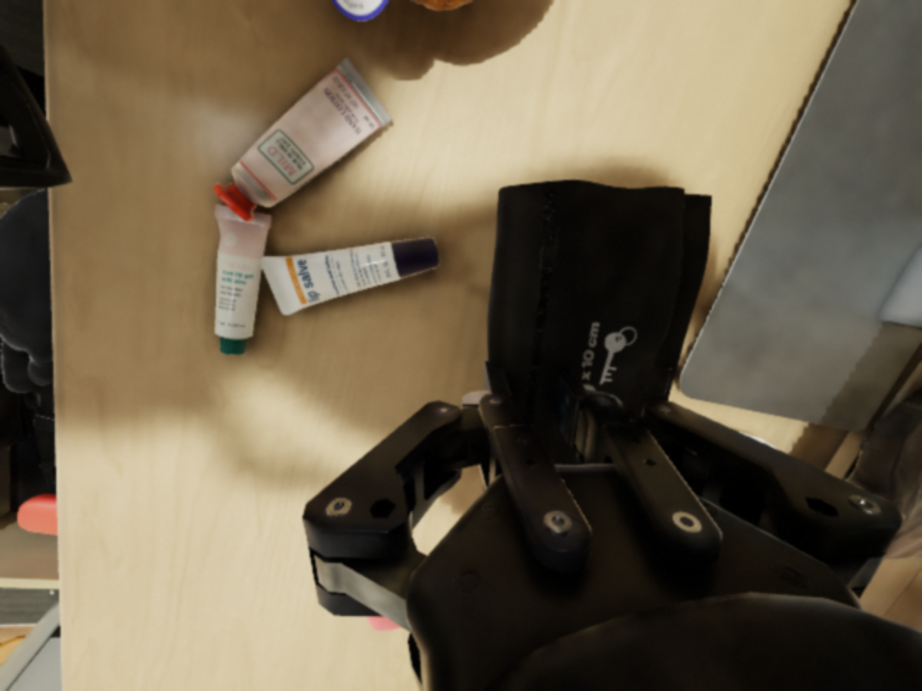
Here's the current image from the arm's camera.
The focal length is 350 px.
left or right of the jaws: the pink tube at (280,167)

left

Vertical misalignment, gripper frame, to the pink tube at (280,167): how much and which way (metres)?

0.094 metres up

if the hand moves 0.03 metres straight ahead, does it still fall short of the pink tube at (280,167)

no

